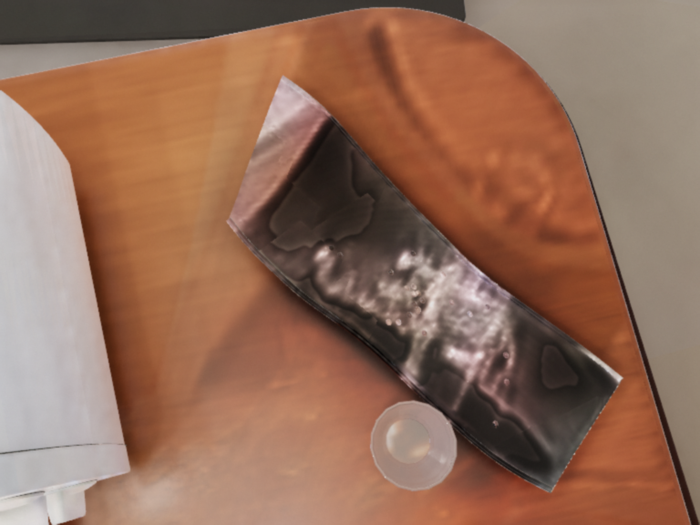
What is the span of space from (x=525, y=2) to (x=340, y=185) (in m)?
1.122

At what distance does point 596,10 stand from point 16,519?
1438 millimetres

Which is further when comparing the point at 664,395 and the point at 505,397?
the point at 664,395

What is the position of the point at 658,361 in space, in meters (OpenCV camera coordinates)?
(0.560, 0.180, 1.260)

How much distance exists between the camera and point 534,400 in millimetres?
457

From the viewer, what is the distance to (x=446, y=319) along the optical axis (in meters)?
0.484

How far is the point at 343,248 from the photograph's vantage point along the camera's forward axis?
19.26 inches

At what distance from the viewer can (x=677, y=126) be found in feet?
4.486

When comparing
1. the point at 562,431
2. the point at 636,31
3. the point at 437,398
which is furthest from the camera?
the point at 636,31

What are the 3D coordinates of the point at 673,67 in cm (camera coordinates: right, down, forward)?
(65.1, -39.2, 139.7)

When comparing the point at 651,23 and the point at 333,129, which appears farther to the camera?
the point at 651,23

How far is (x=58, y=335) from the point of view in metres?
0.376

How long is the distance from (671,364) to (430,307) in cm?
94.7

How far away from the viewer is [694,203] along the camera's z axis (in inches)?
52.34

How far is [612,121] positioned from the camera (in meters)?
1.372

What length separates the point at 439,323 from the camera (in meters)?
0.484

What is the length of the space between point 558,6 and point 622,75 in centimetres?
19.6

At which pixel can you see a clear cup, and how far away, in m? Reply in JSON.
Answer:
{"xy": [401, 452], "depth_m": 0.466}
